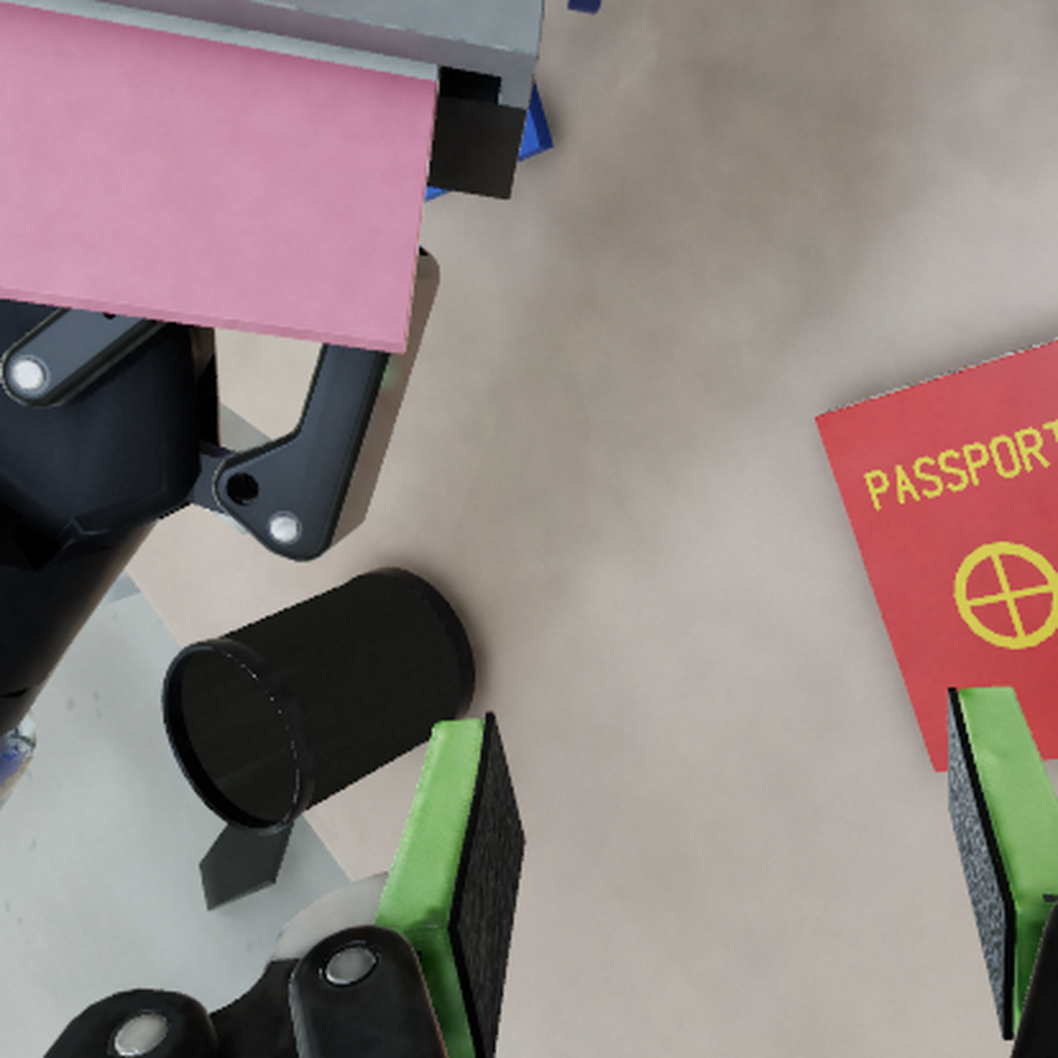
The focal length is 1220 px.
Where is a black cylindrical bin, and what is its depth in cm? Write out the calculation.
Location: (297, 742)
Endpoints: (181, 770), (452, 606)
Size in pixels = sqrt((452 - 181)^2 + (770 - 606)^2) = 317 px
Physical size ≈ 12.5 cm
Distance from the camera = focal length * physical size / size in pixels = 1220 * 12.5 / 317 = 48.1 cm
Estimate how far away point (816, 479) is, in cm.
41.5
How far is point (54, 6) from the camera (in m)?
0.147
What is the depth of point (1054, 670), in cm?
37.3
